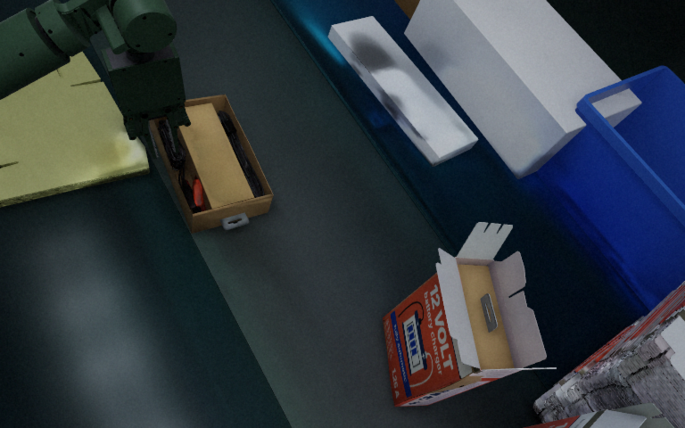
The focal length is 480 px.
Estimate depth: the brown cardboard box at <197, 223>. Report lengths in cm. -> 87.5 cm.
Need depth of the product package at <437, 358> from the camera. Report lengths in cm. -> 72.2 cm.
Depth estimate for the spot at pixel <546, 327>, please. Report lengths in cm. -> 102.8 cm.
